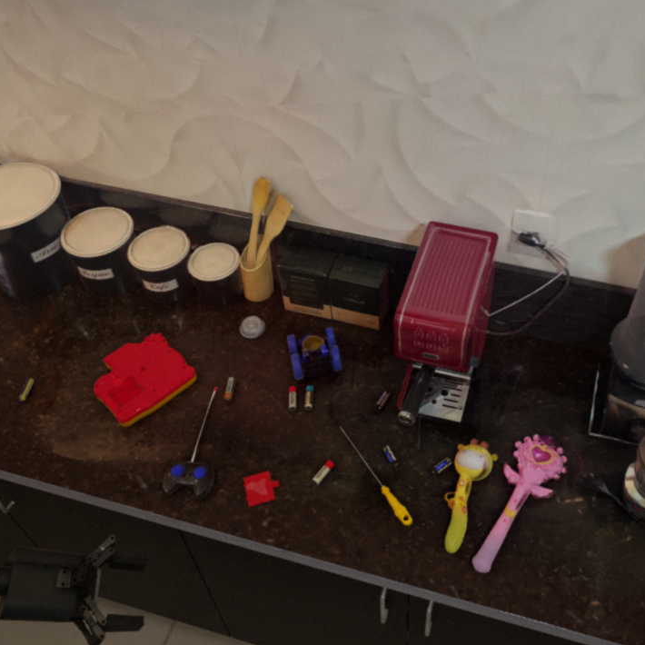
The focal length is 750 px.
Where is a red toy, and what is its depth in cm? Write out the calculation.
Location: (125, 394)
Opposite edges: (103, 402), (176, 350)
Size in the image = √((176 − 103)² + (402 − 350)²) = 90 px
Real size ≈ 16.9 cm
Distance from the camera = focal length × real size ÷ size in the image = 750 × 16.9 ÷ 90 = 140.8 cm
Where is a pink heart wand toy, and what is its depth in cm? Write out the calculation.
Location: (535, 456)
Opposite edges: (475, 569), (552, 437)
Size in the image = √((552 − 475)² + (569 − 437)²) = 153 px
Real size ≈ 28.7 cm
Distance from the camera = focal length × real size ÷ size in the image = 750 × 28.7 ÷ 153 = 140.7 cm
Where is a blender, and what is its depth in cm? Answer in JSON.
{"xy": [630, 401], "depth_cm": 137.6}
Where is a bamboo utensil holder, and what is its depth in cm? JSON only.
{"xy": [253, 284], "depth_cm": 164.1}
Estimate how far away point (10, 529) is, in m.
1.727
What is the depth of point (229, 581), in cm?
157.2
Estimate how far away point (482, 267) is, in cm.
134.4
